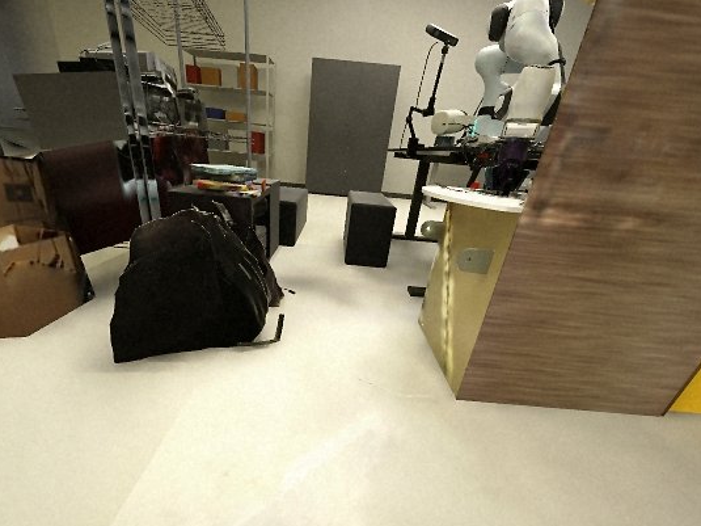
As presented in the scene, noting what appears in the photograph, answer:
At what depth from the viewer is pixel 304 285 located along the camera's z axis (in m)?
1.38

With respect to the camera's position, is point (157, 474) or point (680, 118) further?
point (680, 118)

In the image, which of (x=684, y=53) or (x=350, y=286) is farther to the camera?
(x=350, y=286)

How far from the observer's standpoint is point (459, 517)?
1.829 ft

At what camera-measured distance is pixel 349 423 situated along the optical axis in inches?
27.72

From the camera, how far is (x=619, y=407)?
2.877ft

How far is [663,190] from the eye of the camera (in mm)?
635

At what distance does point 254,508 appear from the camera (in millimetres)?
504

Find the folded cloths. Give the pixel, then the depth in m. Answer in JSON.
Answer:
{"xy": [235, 176], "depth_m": 1.022}

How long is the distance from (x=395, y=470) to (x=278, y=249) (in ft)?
4.72

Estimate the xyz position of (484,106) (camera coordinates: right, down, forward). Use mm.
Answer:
(611, -731, 1342)

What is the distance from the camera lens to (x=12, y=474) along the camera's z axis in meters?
0.47

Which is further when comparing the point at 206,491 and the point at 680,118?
the point at 680,118

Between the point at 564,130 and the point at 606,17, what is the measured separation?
0.17 metres

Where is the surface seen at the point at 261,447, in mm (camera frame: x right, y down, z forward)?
(-211, 426, 607)

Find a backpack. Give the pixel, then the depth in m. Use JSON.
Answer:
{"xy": [176, 269], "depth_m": 0.757}

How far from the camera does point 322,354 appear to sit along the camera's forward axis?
0.92 metres

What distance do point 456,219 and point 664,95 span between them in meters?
0.47

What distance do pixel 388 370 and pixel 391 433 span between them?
0.723 feet
